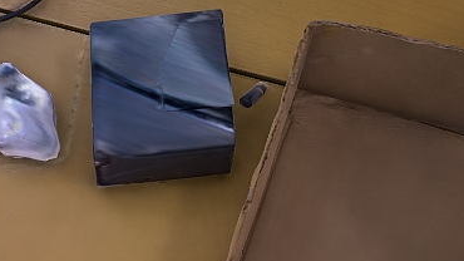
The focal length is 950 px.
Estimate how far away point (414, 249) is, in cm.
61.7
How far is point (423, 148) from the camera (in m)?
0.65
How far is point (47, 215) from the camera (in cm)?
65.0
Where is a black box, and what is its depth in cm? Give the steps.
Pixel: (149, 68)
Edges: (151, 16), (168, 180)
Apparent span = √((168 − 151)² + (180 − 16)²) = 165 px
True span ≈ 11.3 cm
Distance from the camera = focal length × true span / apparent span = 950 × 11.3 / 165 = 65.1 cm
